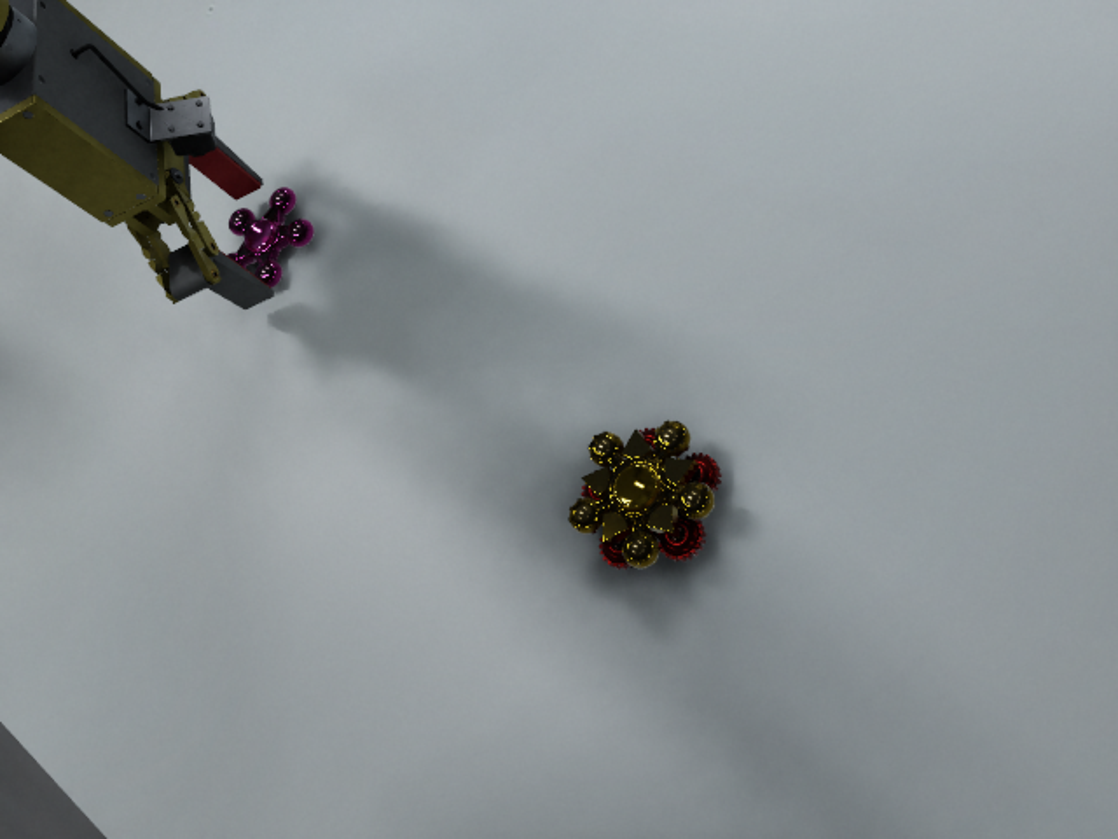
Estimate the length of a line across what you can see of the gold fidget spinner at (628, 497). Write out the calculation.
Actual size ≈ 6.7 cm
Edges: (569, 521), (694, 472)
Apparent size = √((694 - 569)² + (521 - 472)²) = 134 px
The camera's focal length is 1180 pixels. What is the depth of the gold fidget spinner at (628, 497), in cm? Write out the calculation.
Depth = focal length · actual size / apparent size = 1180 · 6.7 / 134 = 59.0 cm
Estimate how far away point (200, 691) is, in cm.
68.2
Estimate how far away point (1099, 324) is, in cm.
53.5
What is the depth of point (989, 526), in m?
0.524
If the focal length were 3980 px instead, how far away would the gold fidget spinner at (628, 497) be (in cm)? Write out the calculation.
Depth = focal length · actual size / apparent size = 3980 · 6.7 / 134 = 199.0 cm
